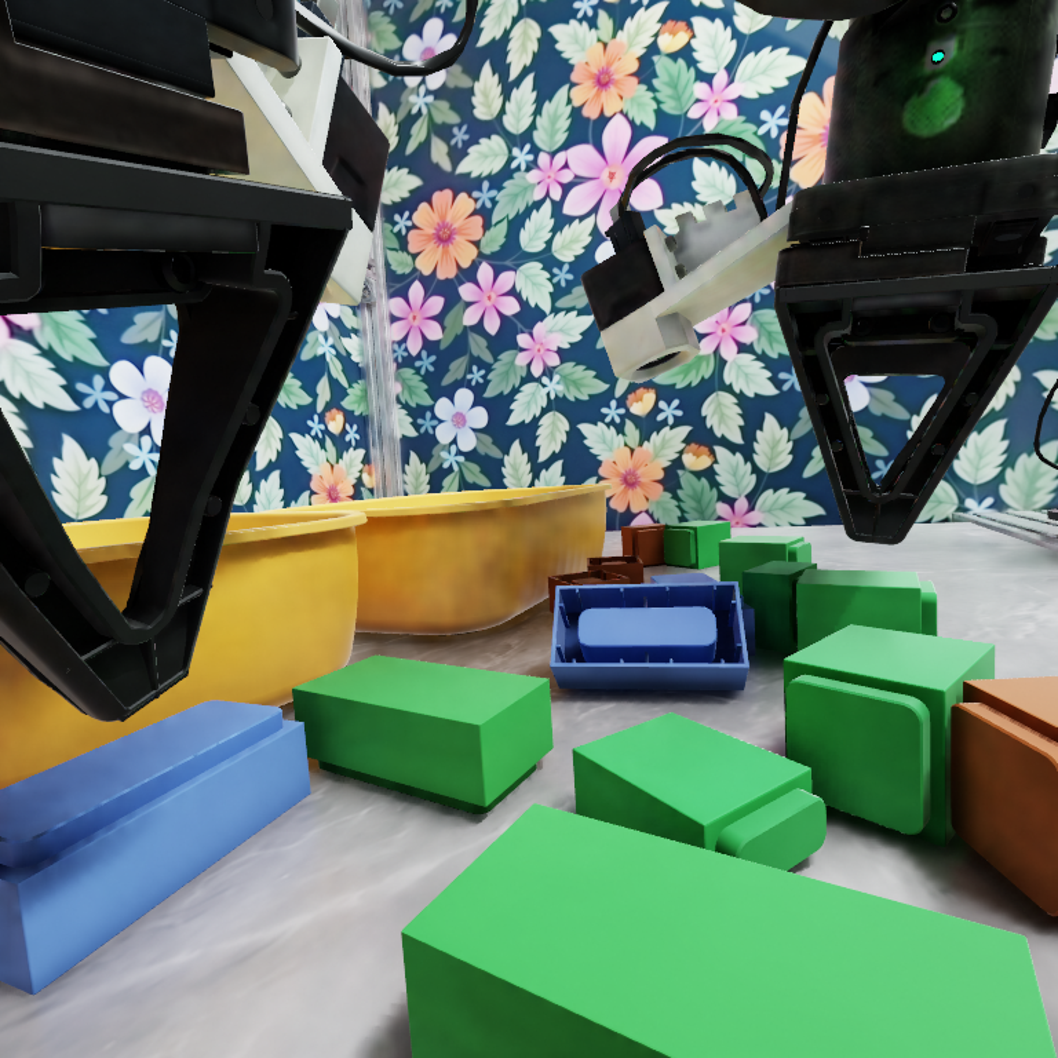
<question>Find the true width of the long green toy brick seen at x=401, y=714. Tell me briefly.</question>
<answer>I'd say 3.8 cm.</answer>
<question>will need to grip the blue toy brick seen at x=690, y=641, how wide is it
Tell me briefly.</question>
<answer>Looks like 3.6 cm.</answer>
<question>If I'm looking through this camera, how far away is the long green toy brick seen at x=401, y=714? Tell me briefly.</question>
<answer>14.6 cm.</answer>
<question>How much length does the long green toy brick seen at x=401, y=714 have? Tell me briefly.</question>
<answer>It measures roughly 7.0 cm.</answer>
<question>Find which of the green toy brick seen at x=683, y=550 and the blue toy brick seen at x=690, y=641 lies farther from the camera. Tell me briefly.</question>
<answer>The green toy brick is farther.</answer>
